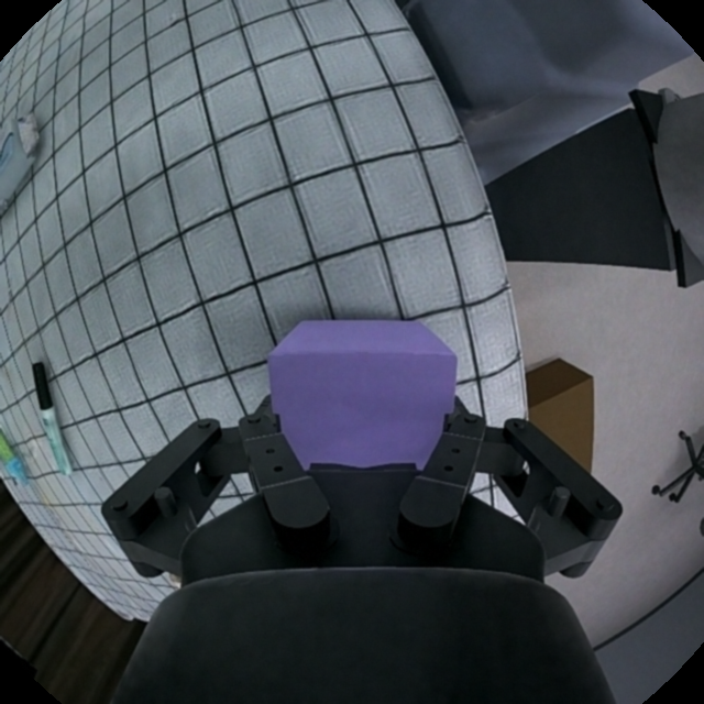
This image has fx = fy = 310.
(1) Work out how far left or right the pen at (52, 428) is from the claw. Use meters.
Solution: left 0.286 meters
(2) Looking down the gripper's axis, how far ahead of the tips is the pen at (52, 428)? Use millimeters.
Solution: 19 millimeters
